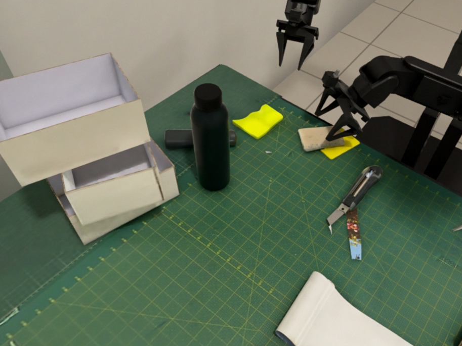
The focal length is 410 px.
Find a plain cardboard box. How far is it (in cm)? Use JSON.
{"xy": [45, 138], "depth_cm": 59.1}
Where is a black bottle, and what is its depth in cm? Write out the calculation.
Pixel: (215, 153)
Opposite edges: (194, 147), (229, 146)
Apparent size = sqrt((229 - 194)**2 + (147 - 146)**2) = 35 px
True size ~ 6.8 cm
Distance = focal length * true size / apparent size = 410 * 6.8 / 35 = 79.7 cm
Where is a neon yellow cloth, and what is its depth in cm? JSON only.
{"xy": [256, 121], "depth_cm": 102.1}
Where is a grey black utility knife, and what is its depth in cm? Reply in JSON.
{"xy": [374, 176], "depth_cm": 91.4}
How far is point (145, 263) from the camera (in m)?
0.76
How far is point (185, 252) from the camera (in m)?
0.78
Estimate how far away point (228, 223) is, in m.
0.83
